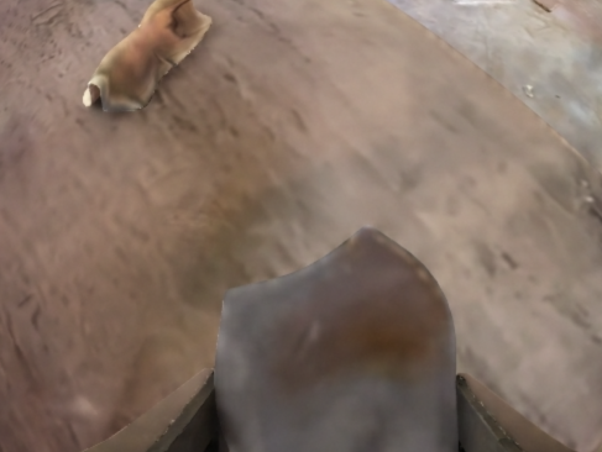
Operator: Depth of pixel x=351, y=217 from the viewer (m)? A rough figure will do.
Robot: 0.16
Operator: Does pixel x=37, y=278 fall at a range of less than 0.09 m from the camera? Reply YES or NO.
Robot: NO
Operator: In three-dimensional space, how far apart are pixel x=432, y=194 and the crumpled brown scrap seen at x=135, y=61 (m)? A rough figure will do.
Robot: 0.14
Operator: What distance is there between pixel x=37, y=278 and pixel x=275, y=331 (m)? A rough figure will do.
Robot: 0.11
